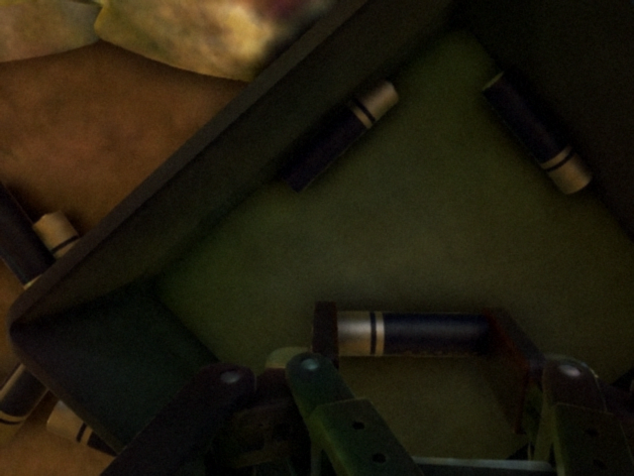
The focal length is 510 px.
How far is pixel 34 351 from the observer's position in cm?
13.5

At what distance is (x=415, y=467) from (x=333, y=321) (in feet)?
0.226

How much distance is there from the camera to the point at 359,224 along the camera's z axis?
0.172 meters

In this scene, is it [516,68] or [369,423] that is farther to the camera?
[516,68]

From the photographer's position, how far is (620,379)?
0.182m

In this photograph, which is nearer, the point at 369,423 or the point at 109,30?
the point at 369,423

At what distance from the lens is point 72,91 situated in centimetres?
16.8

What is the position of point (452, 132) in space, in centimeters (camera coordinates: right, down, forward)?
(4.4, -3.4, 16.5)

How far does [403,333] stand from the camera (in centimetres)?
15.8

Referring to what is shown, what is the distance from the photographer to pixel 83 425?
177 mm

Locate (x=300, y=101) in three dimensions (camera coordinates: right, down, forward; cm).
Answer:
(-0.4, -3.6, 13.5)

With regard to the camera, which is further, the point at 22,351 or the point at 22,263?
the point at 22,263

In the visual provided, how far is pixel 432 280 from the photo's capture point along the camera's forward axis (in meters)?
0.176

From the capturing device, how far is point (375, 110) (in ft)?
0.509

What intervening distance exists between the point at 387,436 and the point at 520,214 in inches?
4.21

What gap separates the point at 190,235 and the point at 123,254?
0.028 m

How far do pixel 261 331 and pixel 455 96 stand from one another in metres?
0.102
